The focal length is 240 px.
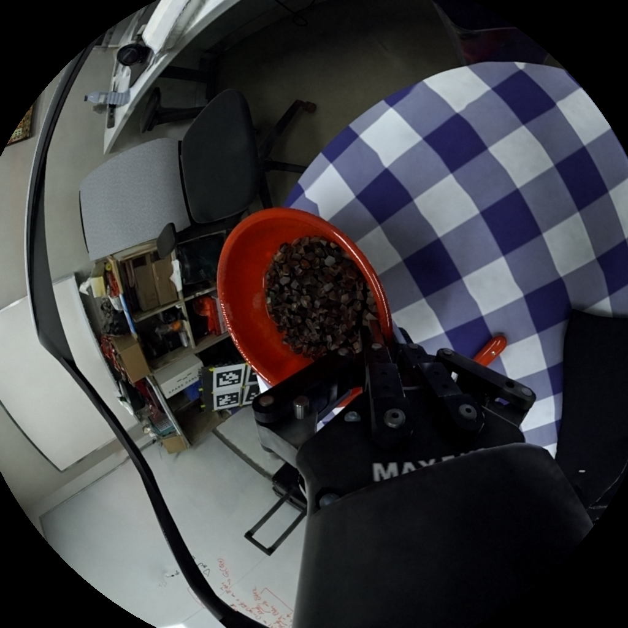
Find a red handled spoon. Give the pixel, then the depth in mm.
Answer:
(492, 353), 180 mm

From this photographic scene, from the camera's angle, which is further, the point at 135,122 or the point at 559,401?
the point at 135,122

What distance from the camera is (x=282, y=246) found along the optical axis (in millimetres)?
203

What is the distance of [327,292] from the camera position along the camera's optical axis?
19.2 cm

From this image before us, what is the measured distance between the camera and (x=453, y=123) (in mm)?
134

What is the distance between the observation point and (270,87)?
34.79 inches

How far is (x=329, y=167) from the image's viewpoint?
0.721 ft

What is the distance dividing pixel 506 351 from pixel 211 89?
80.43 inches

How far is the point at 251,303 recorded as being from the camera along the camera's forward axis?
0.783ft

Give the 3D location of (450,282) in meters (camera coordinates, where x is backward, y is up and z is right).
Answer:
(-0.195, 0.029, 0.124)

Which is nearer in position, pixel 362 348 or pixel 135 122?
pixel 362 348

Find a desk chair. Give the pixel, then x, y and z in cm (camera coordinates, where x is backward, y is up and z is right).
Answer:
[145, 205], at (-78.3, 46.0, -71.6)

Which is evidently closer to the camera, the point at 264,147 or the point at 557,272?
the point at 557,272

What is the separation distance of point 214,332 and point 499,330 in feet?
5.55

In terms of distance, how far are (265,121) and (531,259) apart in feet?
4.55

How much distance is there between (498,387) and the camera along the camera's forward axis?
0.08 metres

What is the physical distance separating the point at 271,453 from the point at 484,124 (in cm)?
188.6

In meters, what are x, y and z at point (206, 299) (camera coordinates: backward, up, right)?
(-1.476, 0.094, -0.704)

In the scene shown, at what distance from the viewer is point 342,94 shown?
73.8 centimetres

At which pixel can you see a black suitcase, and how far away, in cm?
(285, 474), 112.8 cm
